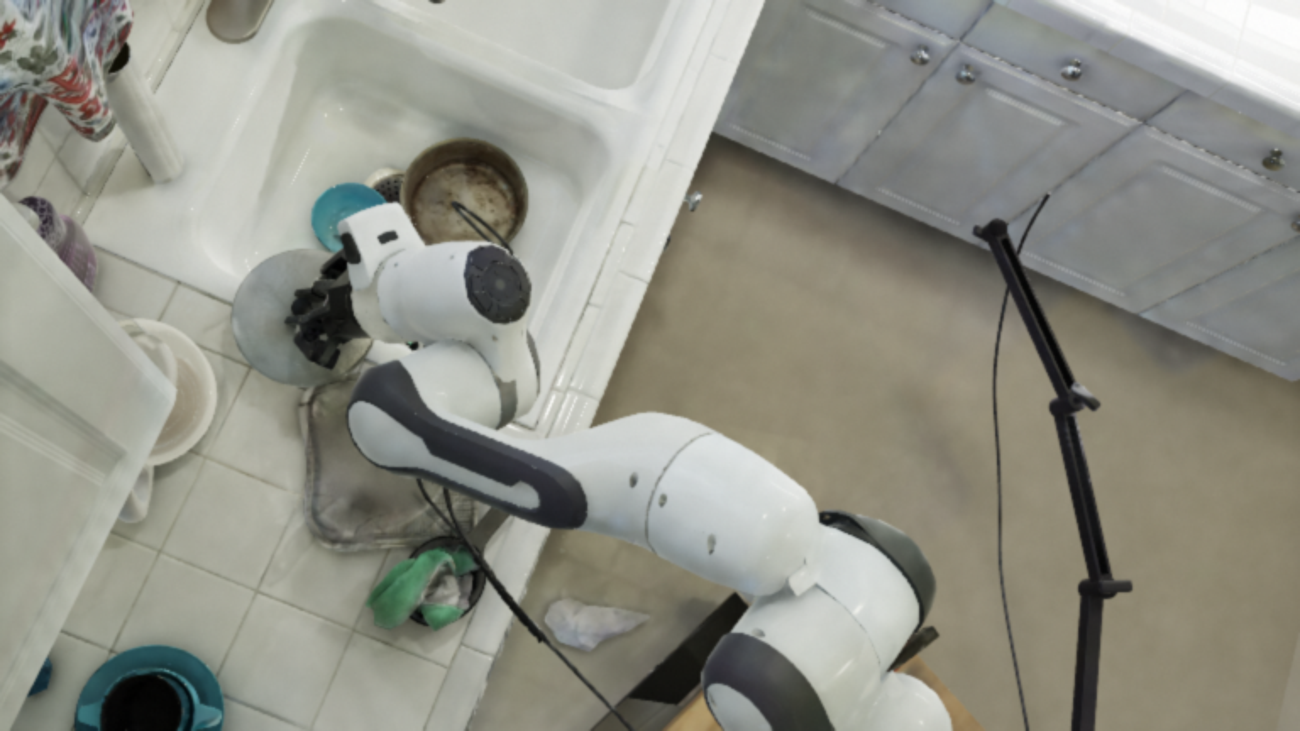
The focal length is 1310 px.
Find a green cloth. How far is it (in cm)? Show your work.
Pixel: (440, 588)
Edges: (374, 612), (471, 575)
Apparent size = √((471 − 374)² + (612 − 575)²) = 104 px
True size ≈ 11.2 cm
Distance from the camera = focal length × true size / apparent size = 1310 × 11.2 / 104 = 141.1 cm
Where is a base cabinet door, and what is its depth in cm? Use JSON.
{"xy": [1033, 141], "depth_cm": 213.0}
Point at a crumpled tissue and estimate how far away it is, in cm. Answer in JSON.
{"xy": [586, 626], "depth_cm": 234.9}
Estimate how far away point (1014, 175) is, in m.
2.260
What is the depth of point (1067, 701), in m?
2.487
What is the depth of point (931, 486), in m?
2.536
